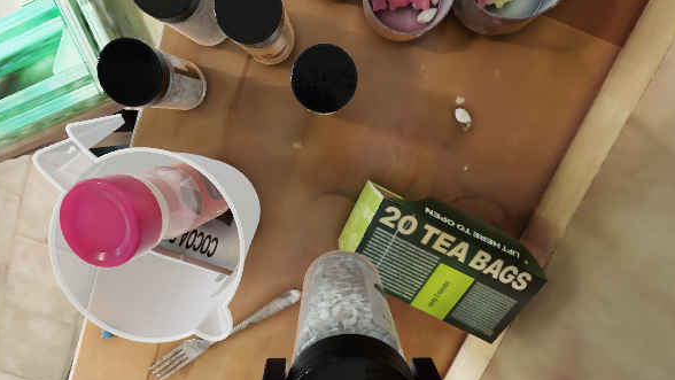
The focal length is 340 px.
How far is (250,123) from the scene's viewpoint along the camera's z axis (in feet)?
1.05

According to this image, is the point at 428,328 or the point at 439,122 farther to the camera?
the point at 428,328

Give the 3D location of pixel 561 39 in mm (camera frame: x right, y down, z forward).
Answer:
(196, -132, 314)

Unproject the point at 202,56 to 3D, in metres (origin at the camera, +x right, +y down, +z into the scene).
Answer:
(-0.124, -0.121, 0.305)

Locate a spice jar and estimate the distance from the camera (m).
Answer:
(354, 347), 0.109 m

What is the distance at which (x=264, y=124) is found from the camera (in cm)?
32.0

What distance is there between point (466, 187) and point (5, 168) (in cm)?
159.1

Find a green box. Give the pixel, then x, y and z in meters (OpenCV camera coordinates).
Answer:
[423,255], at (0.062, 0.048, 0.257)

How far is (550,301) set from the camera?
289mm

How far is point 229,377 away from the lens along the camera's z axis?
373 millimetres

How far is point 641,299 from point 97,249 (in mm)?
333

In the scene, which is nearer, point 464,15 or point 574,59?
point 464,15

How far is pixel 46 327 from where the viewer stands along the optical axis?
131.6 cm

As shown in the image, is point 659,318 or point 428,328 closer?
point 659,318

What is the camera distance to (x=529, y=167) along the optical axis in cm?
33.6

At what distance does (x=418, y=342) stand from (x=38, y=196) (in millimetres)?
1472

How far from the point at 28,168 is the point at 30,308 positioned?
1.881 feet

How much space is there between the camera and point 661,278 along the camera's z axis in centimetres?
22.2

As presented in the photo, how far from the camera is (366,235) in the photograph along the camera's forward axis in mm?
258
